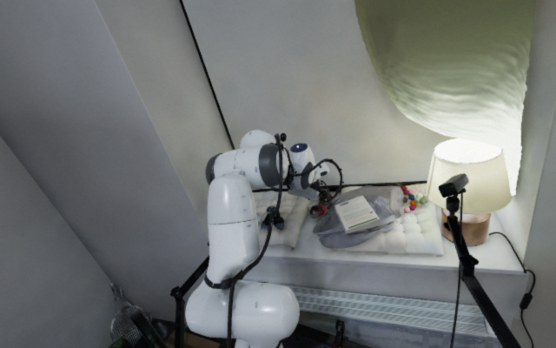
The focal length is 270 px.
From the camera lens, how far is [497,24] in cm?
70.5

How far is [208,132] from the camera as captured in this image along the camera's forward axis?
1.40 m

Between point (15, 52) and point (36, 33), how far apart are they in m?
0.18

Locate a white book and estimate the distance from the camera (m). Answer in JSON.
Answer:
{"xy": [362, 214], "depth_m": 1.115}

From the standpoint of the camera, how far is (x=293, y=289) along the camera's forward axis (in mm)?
1299

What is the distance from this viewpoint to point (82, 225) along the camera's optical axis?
166.8 cm

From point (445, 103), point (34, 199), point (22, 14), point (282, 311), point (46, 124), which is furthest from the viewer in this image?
point (34, 199)

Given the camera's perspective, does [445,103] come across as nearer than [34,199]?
Yes

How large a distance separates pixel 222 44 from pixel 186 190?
70.1 cm

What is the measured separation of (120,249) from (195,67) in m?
1.17

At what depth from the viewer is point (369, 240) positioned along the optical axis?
110.4cm

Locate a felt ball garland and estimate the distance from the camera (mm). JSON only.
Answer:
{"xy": [417, 202], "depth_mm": 1160}

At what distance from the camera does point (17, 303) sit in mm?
1467

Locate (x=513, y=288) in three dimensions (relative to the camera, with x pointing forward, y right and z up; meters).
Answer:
(0.949, 0.816, -0.395)

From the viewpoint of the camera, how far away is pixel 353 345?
2.693 ft

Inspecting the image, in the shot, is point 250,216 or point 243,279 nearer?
point 250,216

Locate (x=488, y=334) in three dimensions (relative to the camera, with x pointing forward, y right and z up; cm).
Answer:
(93.6, 71.9, -54.7)

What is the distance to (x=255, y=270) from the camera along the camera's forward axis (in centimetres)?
135.0

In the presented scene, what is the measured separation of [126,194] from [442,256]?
142.0 centimetres
